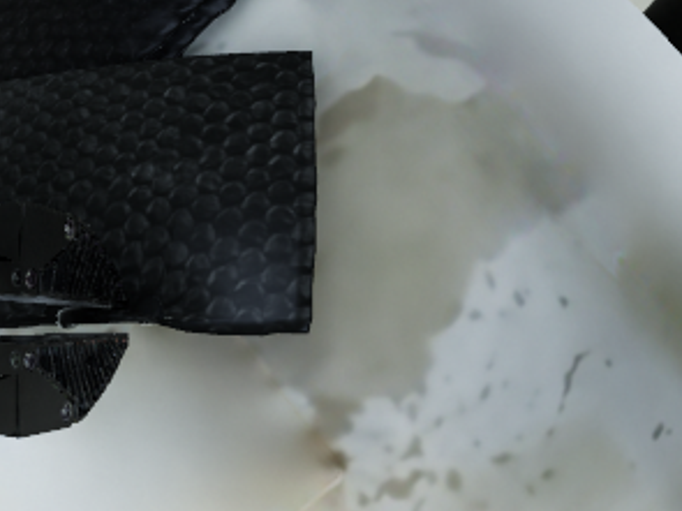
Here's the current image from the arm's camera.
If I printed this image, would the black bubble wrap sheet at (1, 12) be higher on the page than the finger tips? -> Yes.
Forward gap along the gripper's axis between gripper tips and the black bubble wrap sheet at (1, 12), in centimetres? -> 3.4 cm.
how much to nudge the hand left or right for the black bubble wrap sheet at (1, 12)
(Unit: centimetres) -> Left: 10.3 cm.
